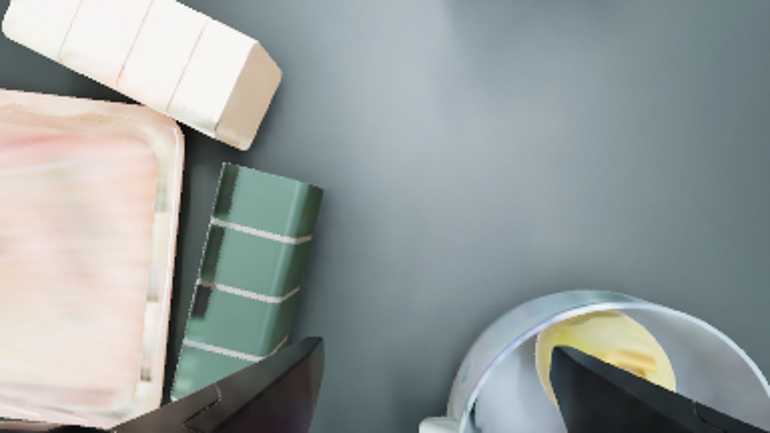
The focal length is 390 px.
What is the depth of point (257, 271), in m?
0.15
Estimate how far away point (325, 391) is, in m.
0.19
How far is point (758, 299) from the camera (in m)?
0.19
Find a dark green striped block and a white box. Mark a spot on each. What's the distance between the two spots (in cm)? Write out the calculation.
Dark green striped block: pixel (255, 219), depth ≈ 15.1 cm
White box: pixel (197, 63), depth ≈ 14.8 cm
Difference in the image plane ≈ 6.3 cm
Depth difference = 15.1 − 14.8 = 0.3 cm
Straight-line distance = √(difference in the image plane² + depth difference²) = √(6.3² + 0.3²) = 6.3 cm
